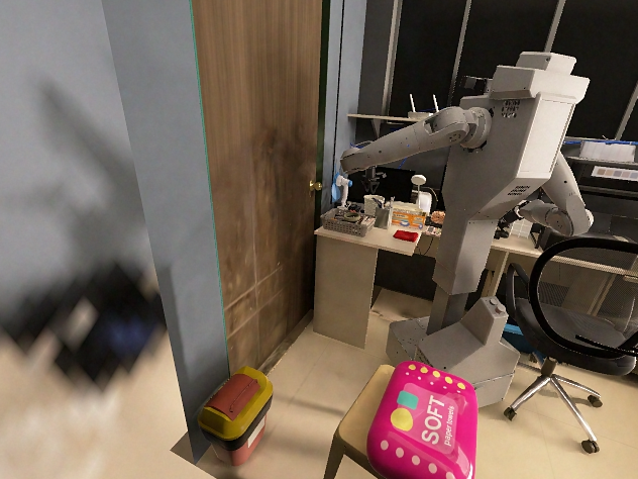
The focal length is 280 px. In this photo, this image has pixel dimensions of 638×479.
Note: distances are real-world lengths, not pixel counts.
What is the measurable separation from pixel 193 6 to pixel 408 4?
1.623m

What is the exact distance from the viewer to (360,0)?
5.779 ft

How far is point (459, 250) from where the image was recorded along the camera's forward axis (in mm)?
1249

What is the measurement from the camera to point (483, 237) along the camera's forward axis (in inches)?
49.26

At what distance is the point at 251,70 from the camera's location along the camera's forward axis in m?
1.123

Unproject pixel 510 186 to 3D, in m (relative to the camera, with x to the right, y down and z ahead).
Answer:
(0.716, -0.198, 1.000)

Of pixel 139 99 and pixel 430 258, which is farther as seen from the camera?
pixel 430 258

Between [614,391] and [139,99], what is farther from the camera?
[614,391]

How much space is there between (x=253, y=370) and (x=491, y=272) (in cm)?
170.7

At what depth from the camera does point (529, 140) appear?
0.914 meters

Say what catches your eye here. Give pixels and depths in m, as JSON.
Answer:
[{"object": "black printer", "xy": [631, 177], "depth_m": 1.296}, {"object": "pink pack", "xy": [425, 421], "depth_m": 0.844}, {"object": "orange cardboard box", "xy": [414, 222], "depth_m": 1.751}, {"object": "black office chair", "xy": [597, 286], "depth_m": 1.034}]

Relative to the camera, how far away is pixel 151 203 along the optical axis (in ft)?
2.664

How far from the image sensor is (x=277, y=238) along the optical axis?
1542 mm

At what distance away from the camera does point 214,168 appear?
106.5 centimetres

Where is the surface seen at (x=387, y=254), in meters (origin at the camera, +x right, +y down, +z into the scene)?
(0.588, 0.125, 2.376)

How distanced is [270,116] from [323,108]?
472mm

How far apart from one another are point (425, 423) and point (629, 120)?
207.2cm

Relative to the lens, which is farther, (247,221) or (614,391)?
(614,391)
